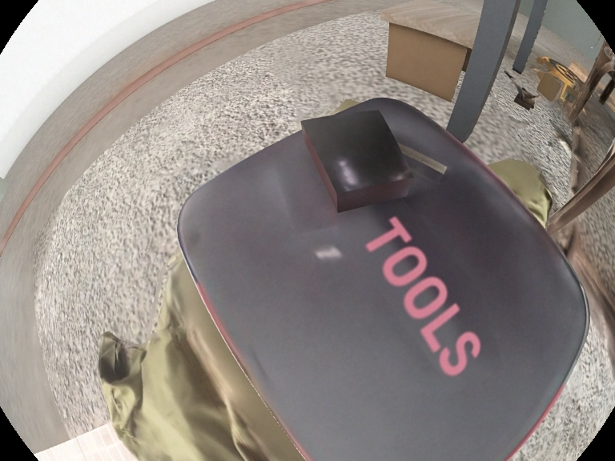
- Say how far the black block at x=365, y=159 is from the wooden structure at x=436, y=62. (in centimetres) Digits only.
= 43.4
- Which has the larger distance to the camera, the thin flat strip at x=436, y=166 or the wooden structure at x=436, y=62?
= wooden structure
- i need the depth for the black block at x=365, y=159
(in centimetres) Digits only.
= 16.7
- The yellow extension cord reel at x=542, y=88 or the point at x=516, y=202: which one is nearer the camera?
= point at x=516, y=202
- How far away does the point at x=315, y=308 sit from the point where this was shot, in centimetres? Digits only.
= 15.7
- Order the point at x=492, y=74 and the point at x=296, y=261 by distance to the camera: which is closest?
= point at x=296, y=261
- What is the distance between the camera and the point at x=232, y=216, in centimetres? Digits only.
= 19.3
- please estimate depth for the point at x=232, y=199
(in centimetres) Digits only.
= 20.0
